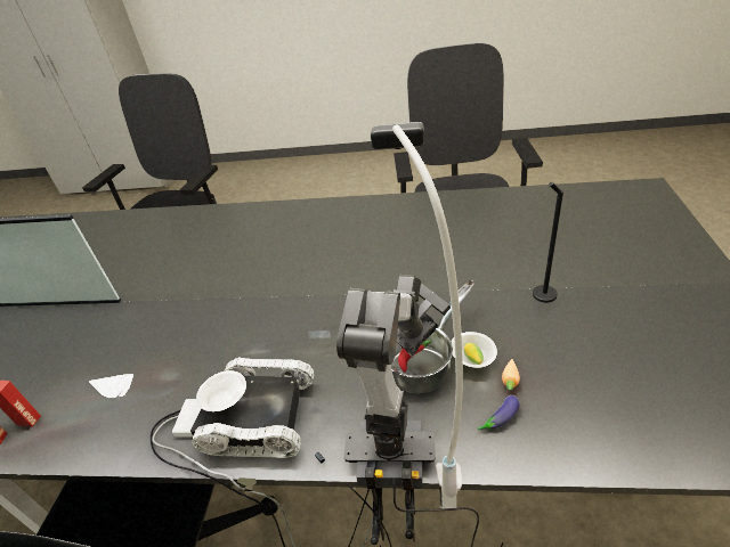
Compare the depth of the white paper at pixel 110,391 and the black tracked vehicle at pixel 242,427. Which is farther? Reply in plain English.
Answer: The white paper lies farther out.
Check: the red box at pixel 9,403 nearer than 7ft to camera? Yes or no?
Answer: Yes
From this vantage point, how far off is the point at 327,528? Reply in plain English.
Answer: The point at 327,528 sits about 5.7ft away.
Tell me how far it is between the black tracked vehicle at pixel 242,427 and the white paper at pixel 110,391. Reply in plain English.
Answer: It comes to 1.6ft.
